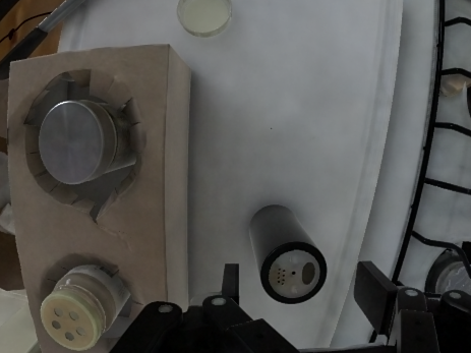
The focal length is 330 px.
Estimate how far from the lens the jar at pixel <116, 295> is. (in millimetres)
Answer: It's 194 mm away.
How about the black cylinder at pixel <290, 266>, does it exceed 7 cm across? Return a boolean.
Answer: false
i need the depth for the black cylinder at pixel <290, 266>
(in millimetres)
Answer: It's roughly 173 mm from the lens.
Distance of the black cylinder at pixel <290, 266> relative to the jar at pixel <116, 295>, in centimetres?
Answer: They're about 11.1 cm apart.
